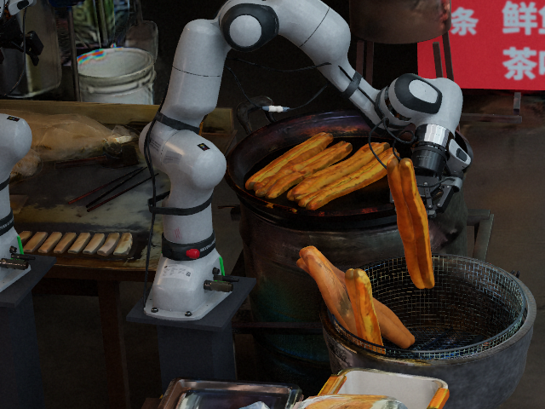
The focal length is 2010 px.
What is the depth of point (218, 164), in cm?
432.8
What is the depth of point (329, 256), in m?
4.858
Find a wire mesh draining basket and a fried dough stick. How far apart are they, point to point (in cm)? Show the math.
Wire mesh draining basket: pixel (477, 341), depth ≈ 463.4 cm
Fried dough stick: pixel (410, 231), depth ≈ 428.5 cm
Offset across the image ≈ 31.5 cm
Depth offset = 463.4 − 428.5 = 34.9 cm
Total distance = √(offset across the image² + depth offset²) = √(31.5² + 34.9²) = 47.0 cm
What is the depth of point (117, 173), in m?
5.311
